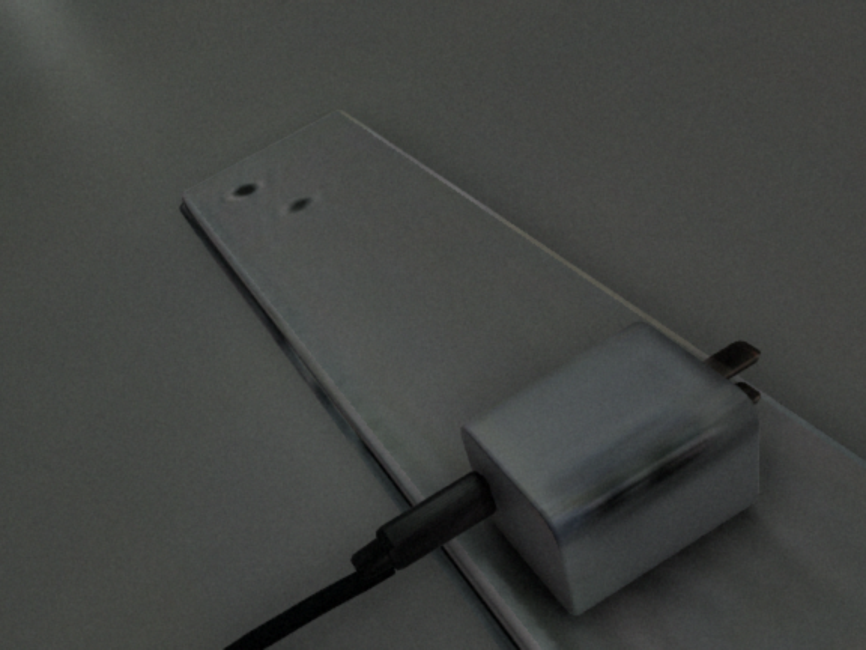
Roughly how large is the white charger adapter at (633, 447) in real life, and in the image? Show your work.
Physical size ≈ 5.7 cm
Edge pixels: (500, 531), (739, 382)
Apparent size = √((739 − 500)² + (531 − 382)²) = 282 px
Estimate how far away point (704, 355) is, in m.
0.212
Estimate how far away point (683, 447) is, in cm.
15.6
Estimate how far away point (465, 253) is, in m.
0.273
